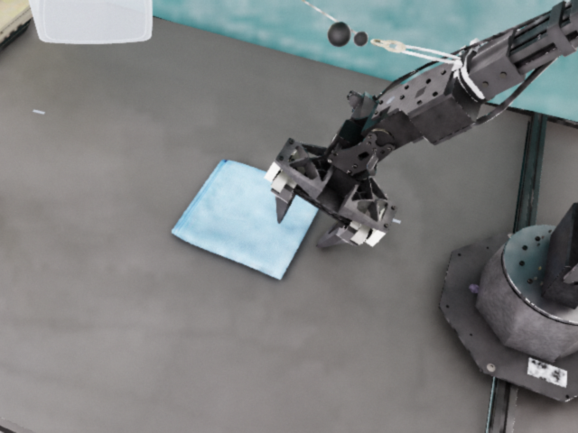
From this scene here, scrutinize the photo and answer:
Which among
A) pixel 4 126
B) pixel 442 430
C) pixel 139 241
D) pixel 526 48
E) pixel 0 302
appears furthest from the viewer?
pixel 4 126

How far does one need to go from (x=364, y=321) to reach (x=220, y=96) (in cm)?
44.3

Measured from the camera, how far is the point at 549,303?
55.5cm

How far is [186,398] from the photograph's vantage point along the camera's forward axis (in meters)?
0.577

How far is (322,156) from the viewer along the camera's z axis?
2.046 feet

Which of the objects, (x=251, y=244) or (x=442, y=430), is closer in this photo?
(x=442, y=430)

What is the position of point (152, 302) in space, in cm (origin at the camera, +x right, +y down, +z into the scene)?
(-15.9, 10.0, 64.6)

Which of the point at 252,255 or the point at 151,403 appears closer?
the point at 151,403

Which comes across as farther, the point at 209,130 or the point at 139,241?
the point at 209,130

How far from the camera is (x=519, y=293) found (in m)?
0.561

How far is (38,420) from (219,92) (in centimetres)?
54.7

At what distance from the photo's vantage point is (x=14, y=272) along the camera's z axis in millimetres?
661

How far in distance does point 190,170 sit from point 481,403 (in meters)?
0.474

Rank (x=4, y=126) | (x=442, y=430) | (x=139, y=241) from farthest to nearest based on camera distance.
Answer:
1. (x=4, y=126)
2. (x=139, y=241)
3. (x=442, y=430)

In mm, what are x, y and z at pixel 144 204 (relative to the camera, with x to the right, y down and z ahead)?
(-192, -16, 739)

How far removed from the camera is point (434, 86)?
46.6 cm

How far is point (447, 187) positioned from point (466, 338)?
25.4 centimetres

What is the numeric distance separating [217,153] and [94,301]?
0.279 m

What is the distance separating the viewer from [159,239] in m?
0.703

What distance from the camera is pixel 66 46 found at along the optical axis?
951 millimetres

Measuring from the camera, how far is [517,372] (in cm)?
58.8

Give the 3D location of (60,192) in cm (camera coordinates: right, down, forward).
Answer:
(-30.6, -3.2, 74.4)

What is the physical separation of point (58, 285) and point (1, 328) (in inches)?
2.94
